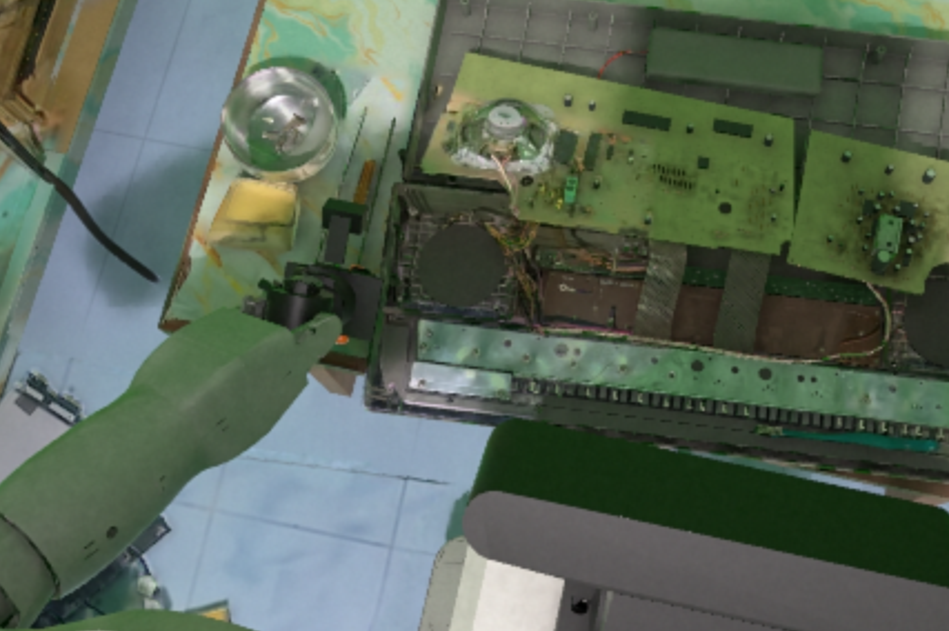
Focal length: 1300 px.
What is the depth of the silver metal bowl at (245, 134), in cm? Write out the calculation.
True span ≈ 13.4 cm
Edge pixels: (254, 73), (305, 177)
Span in the image = √((305 - 254)² + (177 - 73)²) = 116 px
Distance from the camera = focal length × true span / span in the image = 1300 × 13.4 / 116 = 150.2 cm
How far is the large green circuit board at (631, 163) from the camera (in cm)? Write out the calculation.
True span ≈ 39.7 cm
Edge pixels: (438, 124), (792, 197)
Span in the image = √((792 - 438)² + (197 - 124)²) = 361 px
Distance from the camera = focal length × true span / span in the image = 1300 × 39.7 / 361 = 143.0 cm
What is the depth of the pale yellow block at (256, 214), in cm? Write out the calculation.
True span ≈ 9.0 cm
Edge pixels: (218, 210), (297, 220)
Span in the image = √((297 - 218)² + (220 - 210)²) = 80 px
Distance from the camera = focal length × true span / span in the image = 1300 × 9.0 / 80 = 146.2 cm
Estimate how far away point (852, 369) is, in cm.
137.5
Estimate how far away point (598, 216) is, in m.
1.38
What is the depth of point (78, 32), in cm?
211.9
